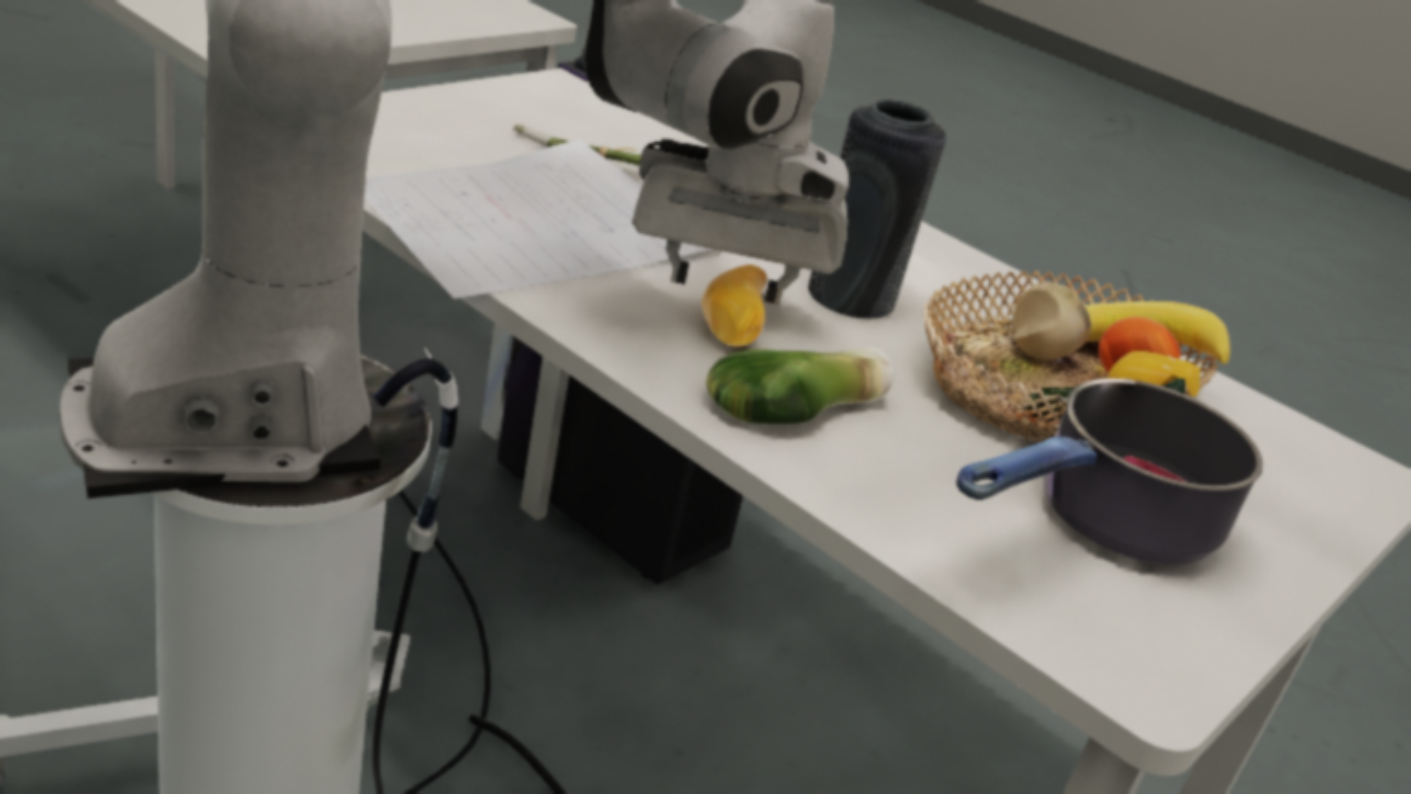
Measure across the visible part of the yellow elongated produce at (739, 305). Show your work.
Actual size ≈ 6.0 cm
Endpoints: (701, 305), (763, 305)
Size in the image = 763 - 701 = 62 px
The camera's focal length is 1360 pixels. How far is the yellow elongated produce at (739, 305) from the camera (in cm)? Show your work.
Distance = focal length × actual size / size in the image = 1360 × 6.0 / 62 = 131.6 cm
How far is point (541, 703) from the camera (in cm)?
188.8
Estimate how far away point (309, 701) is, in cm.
112.7
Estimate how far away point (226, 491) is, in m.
0.976
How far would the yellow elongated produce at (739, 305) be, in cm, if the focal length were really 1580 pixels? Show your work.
Distance = focal length × actual size / size in the image = 1580 × 6.0 / 62 = 152.9 cm
